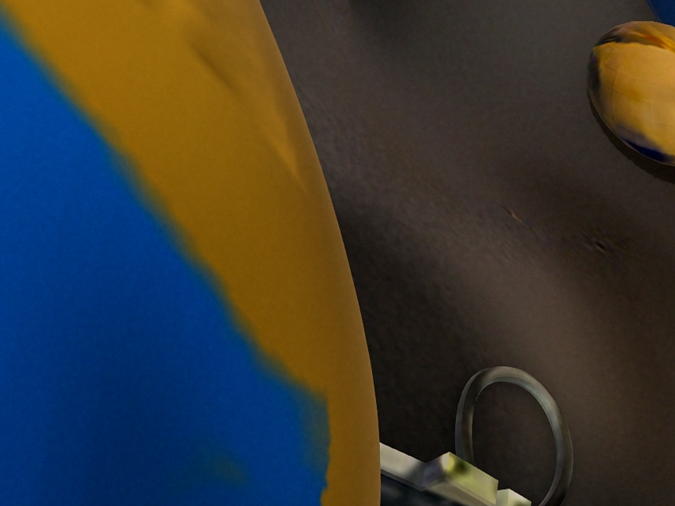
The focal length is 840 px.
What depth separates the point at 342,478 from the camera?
0.09 metres

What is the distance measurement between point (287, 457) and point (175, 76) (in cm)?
3.4

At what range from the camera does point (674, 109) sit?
56.9 centimetres

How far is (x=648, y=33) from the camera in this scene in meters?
0.62

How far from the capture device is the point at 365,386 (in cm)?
9.9

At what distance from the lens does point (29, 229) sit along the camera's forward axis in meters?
0.05

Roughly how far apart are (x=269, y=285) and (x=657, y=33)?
0.62 meters

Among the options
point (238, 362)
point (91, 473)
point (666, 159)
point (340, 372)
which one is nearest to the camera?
point (91, 473)

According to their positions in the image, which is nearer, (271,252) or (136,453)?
(136,453)

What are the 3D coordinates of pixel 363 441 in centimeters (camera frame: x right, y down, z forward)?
(0.3, 2.1, 9.5)

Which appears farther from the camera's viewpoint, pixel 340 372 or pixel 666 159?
pixel 666 159

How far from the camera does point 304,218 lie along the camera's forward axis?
0.275 feet

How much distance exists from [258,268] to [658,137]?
55.2 cm

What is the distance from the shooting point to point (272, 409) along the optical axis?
73 mm

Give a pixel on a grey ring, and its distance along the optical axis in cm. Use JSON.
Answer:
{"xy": [465, 402], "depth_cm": 40.3}

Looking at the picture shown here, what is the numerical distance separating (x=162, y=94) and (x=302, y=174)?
24 millimetres

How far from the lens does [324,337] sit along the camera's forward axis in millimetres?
85

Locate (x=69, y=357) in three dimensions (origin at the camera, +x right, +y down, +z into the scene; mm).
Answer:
(-15, 6, 48)
